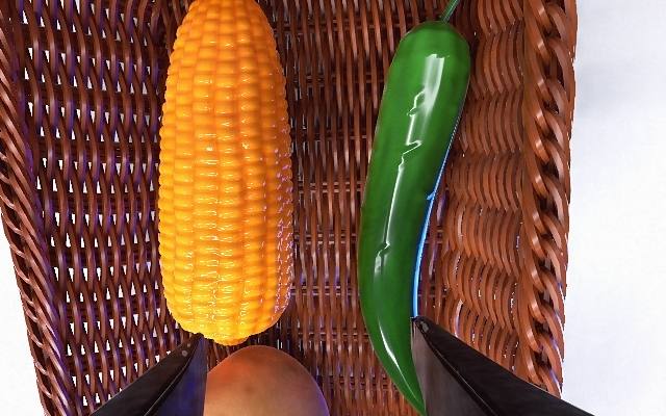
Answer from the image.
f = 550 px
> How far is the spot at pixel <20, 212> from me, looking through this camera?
Around 0.199 m
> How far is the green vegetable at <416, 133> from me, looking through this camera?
Around 0.192 m
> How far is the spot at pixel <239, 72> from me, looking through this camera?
Around 0.191 m
